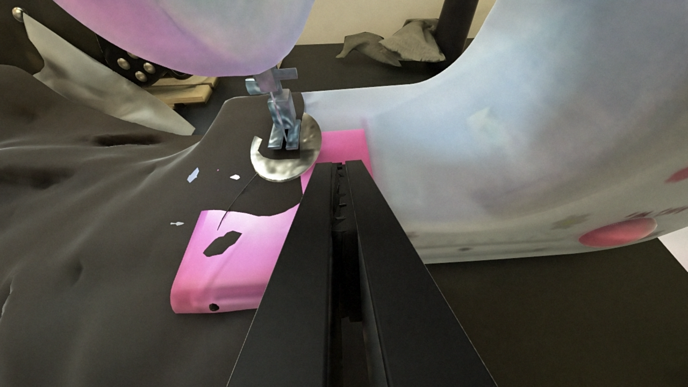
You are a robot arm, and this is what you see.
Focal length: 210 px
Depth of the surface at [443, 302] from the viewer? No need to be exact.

1 inch

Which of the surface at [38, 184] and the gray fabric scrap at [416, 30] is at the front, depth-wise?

the surface at [38, 184]

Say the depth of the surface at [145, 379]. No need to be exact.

3 inches

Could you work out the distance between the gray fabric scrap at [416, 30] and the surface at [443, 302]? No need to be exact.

15 inches

